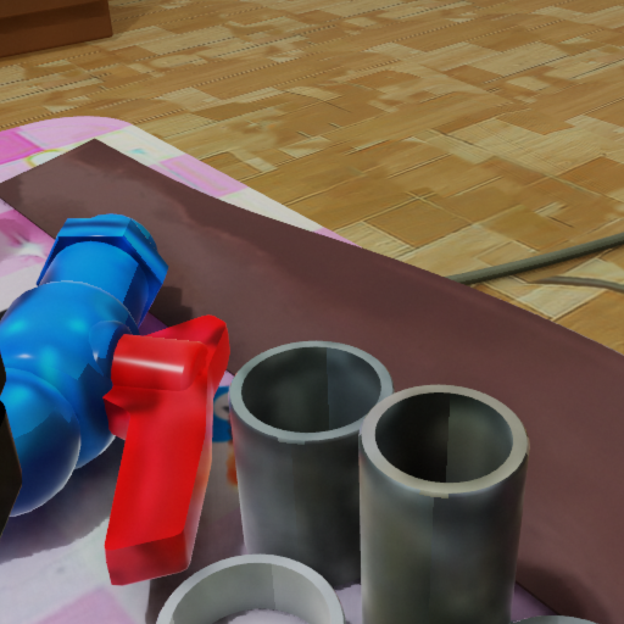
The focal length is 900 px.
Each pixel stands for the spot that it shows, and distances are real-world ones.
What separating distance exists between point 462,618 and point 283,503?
0.04 m

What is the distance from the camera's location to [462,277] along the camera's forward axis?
87.6 cm

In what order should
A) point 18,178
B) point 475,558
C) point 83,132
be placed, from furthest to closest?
point 83,132 → point 18,178 → point 475,558

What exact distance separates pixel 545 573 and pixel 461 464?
3.6 cm

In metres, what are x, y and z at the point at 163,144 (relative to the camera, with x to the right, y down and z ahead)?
(-0.057, -0.064, 0.347)

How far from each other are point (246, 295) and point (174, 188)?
0.235 feet

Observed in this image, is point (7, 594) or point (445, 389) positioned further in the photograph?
point (7, 594)

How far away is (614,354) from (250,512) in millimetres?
82

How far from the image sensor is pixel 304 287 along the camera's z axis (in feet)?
0.79

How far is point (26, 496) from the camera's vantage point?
0.551 feet

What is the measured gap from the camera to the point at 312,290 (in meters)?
0.24

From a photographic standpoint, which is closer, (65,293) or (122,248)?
(65,293)

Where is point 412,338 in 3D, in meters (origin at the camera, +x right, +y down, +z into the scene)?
(0.024, 0.006, 0.215)

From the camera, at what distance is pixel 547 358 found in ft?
0.64

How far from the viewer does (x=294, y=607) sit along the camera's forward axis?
158mm

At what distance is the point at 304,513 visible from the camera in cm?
15.4

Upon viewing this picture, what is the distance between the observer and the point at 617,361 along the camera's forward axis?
18.5 centimetres
